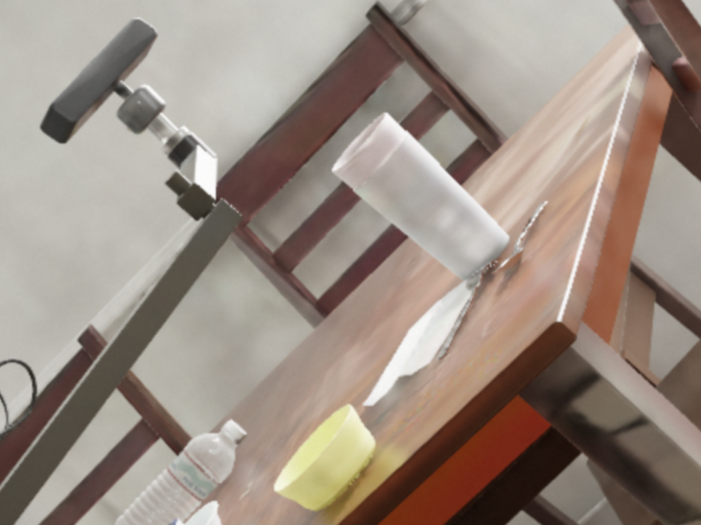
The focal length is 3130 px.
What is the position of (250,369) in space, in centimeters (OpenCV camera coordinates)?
(-15.5, 16.6, 484.9)

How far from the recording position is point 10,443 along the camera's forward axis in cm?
458.4

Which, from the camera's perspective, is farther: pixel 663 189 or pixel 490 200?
pixel 663 189

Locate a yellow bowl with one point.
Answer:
(352,440)

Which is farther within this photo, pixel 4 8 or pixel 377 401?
pixel 4 8

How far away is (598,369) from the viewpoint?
10.047 ft

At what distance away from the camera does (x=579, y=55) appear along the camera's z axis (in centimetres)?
456.6

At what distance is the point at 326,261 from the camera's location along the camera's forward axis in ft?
15.611

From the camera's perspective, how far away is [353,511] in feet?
10.265

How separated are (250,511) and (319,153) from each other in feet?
3.965

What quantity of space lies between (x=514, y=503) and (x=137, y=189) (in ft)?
2.802

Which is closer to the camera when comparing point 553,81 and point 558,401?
point 558,401

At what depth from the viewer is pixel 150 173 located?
475.3cm

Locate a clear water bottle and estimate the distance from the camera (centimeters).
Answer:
(211, 448), 384.1 centimeters

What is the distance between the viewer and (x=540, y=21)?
4.556 metres

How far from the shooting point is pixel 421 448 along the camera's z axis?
3.090 m

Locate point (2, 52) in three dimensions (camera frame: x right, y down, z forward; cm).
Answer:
(-52.5, -31.7, 472.0)

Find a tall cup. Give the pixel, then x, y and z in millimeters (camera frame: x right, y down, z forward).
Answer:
[418,179], at (75, -92, 3459)

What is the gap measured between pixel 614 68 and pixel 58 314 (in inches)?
54.23

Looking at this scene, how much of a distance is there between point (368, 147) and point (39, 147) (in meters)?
1.413
